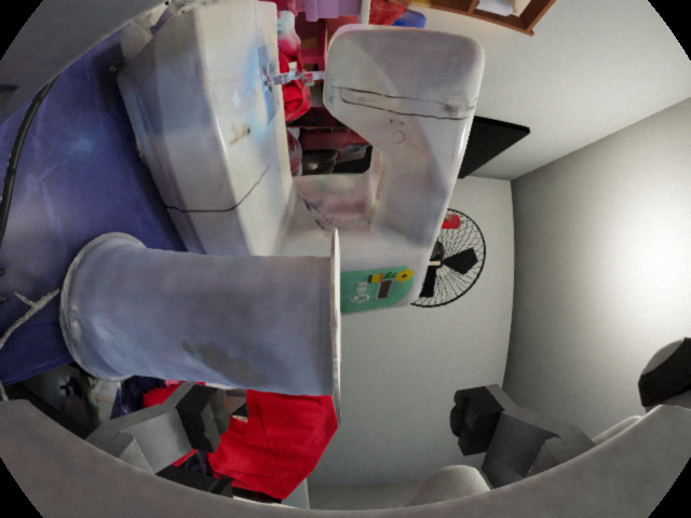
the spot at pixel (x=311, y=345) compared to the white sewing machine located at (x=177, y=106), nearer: spot at pixel (x=311, y=345)
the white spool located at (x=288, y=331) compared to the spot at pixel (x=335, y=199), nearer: white spool located at (x=288, y=331)
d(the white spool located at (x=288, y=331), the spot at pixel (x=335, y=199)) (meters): 0.285
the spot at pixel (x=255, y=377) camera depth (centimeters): 12.6
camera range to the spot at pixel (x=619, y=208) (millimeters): 1023
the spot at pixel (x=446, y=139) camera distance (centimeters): 21.4
